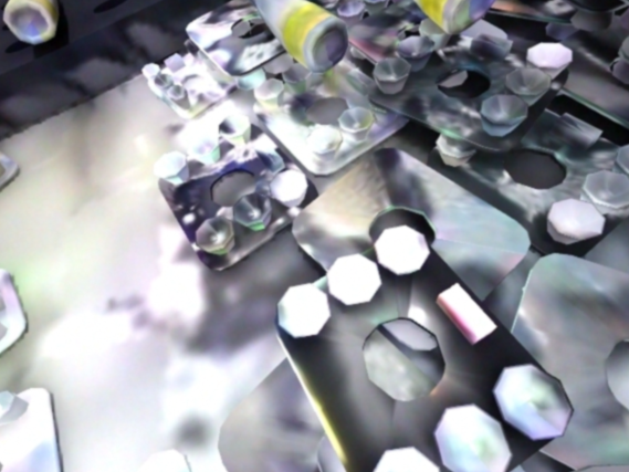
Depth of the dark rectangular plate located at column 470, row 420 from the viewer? ~5.4 centimeters
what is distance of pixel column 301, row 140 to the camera ~11.0 centimeters
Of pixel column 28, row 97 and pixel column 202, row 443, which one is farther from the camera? Pixel column 28, row 97
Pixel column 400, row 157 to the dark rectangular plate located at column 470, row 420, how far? ~6.3 centimeters
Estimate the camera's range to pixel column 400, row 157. ~9.3 centimeters
